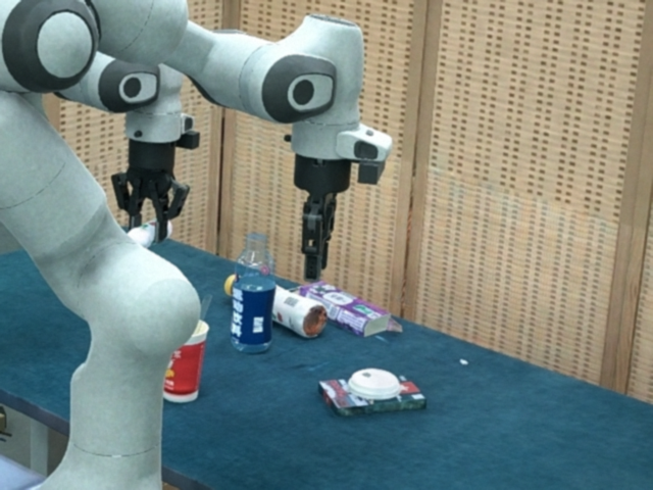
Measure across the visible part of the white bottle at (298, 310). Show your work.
Real size ≈ 5.9 cm
Endpoints: (291, 328), (304, 297)
Size in the image = sqrt((304 - 291)^2 + (328 - 297)^2) = 34 px
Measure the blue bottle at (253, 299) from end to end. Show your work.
Real size ≈ 20.1 cm
Endpoints: (252, 353), (255, 232)
Size in the image = sqrt((255 - 252)^2 + (353 - 232)^2) = 121 px
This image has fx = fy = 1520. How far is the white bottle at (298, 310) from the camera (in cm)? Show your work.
Distance from the camera = focal length * real size / size in the image = 1520 * 5.9 / 34 = 263.8 cm
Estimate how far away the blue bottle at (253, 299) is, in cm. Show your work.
Distance from the camera = focal length * real size / size in the image = 1520 * 20.1 / 121 = 252.5 cm
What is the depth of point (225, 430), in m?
2.248
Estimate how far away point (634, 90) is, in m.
2.712
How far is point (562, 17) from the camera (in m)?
2.777
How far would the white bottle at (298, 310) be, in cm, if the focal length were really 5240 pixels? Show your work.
Distance from the camera = focal length * real size / size in the image = 5240 * 5.9 / 34 = 909.3 cm
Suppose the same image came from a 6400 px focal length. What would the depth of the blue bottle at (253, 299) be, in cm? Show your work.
Distance from the camera = focal length * real size / size in the image = 6400 * 20.1 / 121 = 1063.1 cm
